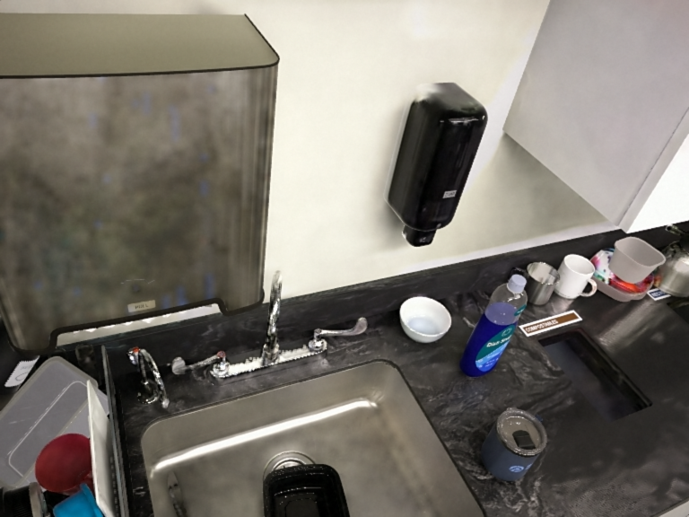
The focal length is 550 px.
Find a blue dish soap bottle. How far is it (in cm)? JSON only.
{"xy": [507, 295], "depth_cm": 103.8}
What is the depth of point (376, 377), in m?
1.221
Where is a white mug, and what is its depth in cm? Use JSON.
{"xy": [571, 278], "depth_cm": 137.7}
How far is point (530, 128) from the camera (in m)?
1.001
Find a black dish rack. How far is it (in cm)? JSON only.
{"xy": [90, 364], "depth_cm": 92.0}
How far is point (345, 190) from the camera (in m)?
1.006
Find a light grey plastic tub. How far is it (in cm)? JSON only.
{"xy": [630, 269], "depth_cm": 139.9}
